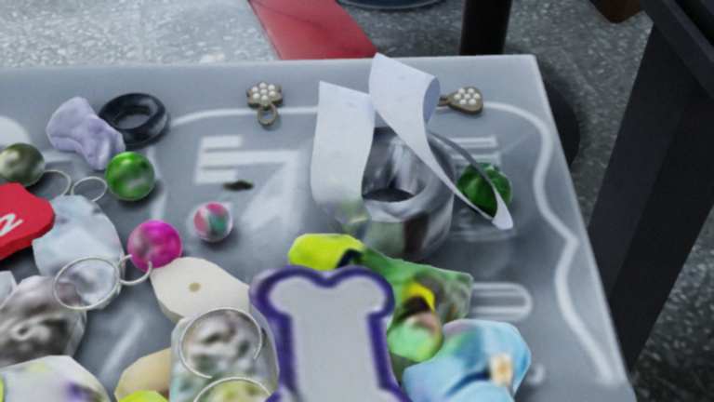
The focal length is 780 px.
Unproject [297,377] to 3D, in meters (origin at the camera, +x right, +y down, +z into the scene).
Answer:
(-0.014, 0.041, 0.180)

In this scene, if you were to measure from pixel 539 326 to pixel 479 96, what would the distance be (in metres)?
0.095

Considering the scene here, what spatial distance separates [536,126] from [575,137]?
1.849 feet

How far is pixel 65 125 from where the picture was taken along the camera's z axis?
10.51 inches

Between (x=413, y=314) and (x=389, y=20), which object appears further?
(x=389, y=20)

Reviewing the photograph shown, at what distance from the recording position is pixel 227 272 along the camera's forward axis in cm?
23.8

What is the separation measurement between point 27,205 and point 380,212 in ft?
0.362

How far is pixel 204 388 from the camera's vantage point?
0.605 feet

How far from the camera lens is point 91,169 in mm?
268

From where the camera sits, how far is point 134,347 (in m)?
0.221

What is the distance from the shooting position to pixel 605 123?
848mm

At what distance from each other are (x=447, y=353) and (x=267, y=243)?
0.074 meters

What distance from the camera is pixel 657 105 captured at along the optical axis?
1.257ft

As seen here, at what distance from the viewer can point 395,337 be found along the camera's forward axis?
20.2cm

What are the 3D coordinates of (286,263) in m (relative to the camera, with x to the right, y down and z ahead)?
(-0.022, 0.019, 0.240)

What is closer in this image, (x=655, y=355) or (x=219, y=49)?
(x=655, y=355)

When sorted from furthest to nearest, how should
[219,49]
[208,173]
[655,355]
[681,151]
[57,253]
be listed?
[219,49]
[655,355]
[681,151]
[208,173]
[57,253]
